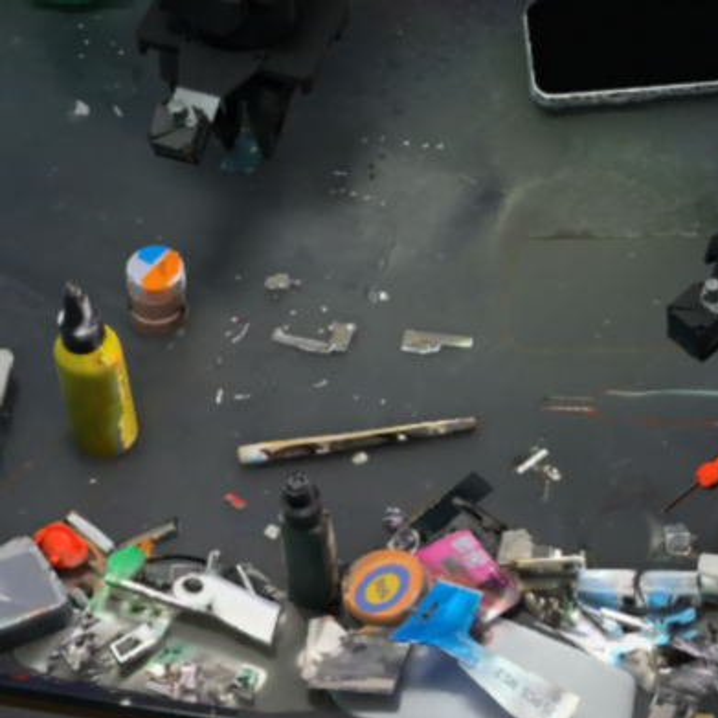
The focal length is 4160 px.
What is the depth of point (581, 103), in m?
2.373
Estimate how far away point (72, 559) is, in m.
2.196
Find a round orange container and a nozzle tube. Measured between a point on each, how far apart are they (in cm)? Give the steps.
Round orange container: pixel (382, 588), depth ≈ 216.2 cm
Nozzle tube: pixel (667, 586), depth ≈ 216.8 cm
Gap across the image ≈ 14.8 cm
Depth gap = 216.8 - 216.2 = 0.6 cm
Total distance = sqrt(gap across the image^2 + depth gap^2) = sqrt(14.8^2 + 0.6^2) = 14.8 cm
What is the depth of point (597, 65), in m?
2.384
